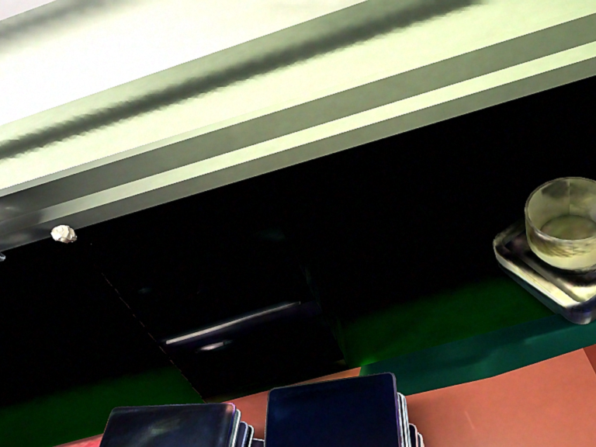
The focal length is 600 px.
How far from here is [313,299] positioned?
2.440ft

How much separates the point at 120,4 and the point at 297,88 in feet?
1.325

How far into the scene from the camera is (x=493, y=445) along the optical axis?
70.6cm

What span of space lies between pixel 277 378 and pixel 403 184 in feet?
1.367

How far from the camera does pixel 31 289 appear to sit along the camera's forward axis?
118.5cm

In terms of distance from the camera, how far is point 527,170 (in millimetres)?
986

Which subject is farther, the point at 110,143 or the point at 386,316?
the point at 386,316

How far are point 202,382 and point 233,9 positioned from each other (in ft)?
1.608

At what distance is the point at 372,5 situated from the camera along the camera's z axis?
2.085 ft

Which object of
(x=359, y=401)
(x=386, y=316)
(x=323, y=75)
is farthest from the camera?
(x=386, y=316)

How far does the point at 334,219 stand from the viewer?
105.3cm

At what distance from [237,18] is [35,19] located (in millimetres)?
382

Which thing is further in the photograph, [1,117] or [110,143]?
[1,117]

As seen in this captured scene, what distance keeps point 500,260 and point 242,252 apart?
15.38 inches

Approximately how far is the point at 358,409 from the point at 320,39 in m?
0.407

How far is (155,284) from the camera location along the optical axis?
2.321 ft

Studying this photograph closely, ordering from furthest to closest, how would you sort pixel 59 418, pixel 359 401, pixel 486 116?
pixel 486 116
pixel 59 418
pixel 359 401

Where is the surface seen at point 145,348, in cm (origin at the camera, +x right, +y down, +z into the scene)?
(-24.8, 20.5, 99.4)

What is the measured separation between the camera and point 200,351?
2.580ft

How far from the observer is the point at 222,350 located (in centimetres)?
79.1

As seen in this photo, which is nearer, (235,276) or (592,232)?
(235,276)

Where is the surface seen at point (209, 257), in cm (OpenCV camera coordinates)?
(-10.0, 3.8, 68.6)

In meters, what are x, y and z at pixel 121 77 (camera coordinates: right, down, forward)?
(-0.202, -0.167, 0.701)
